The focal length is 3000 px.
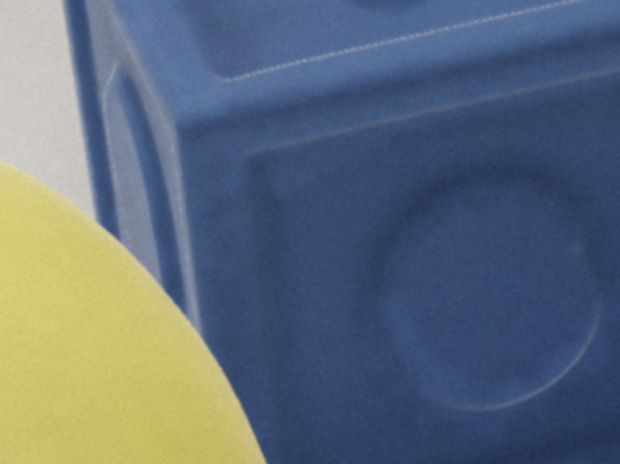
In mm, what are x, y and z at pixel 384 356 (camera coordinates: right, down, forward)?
(7, 11, 277)

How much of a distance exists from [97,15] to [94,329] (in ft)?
0.599

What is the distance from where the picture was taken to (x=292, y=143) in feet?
0.853

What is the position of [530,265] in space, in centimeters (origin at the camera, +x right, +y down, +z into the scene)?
(2.0, 0.3, 27.4)

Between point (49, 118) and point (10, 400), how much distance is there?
24.6cm

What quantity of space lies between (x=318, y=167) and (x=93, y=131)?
53 mm

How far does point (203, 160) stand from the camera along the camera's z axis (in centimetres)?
25.7

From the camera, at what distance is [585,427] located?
29.0 cm

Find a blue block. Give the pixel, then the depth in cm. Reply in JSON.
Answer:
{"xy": [478, 194], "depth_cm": 26.8}

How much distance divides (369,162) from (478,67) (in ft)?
0.043

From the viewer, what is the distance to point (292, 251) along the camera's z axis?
0.267 metres

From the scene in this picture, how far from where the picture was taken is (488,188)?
268 millimetres

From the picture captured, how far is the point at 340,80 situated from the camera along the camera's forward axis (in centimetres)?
25.8

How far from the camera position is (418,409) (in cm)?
28.2

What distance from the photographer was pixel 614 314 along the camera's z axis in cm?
28.3
